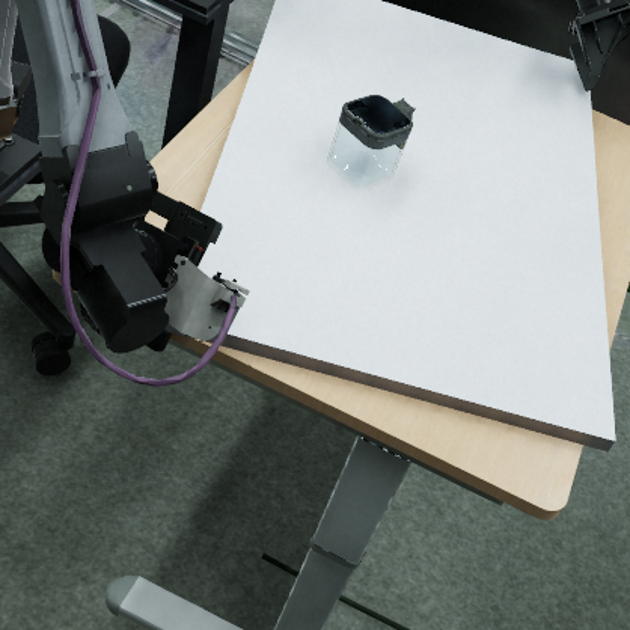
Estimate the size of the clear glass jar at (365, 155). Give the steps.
Physical size ≈ 12.1 cm
Endpoints: (356, 188), (383, 96)
Size in pixels = √((383 − 356)² + (188 − 96)²) = 96 px
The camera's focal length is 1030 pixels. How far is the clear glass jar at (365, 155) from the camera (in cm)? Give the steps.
Distance = focal length × physical size / size in pixels = 1030 × 12.1 / 96 = 129.8 cm
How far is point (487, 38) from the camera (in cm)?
166.7
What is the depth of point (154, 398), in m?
1.837
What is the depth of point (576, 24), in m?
1.510
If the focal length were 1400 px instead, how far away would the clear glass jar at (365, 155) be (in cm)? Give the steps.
Distance = focal length × physical size / size in pixels = 1400 × 12.1 / 96 = 176.5 cm
